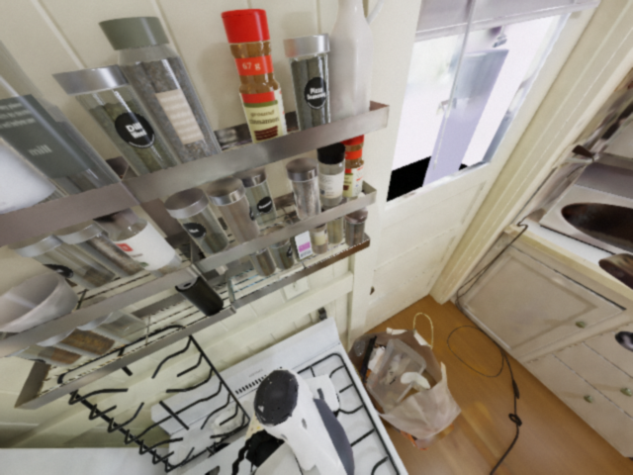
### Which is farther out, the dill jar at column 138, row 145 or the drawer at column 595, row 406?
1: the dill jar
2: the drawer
2

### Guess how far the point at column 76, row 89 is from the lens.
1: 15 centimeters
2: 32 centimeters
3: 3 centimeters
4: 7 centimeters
1

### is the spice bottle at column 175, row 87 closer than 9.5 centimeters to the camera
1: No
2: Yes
1

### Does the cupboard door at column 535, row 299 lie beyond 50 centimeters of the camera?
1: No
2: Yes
2

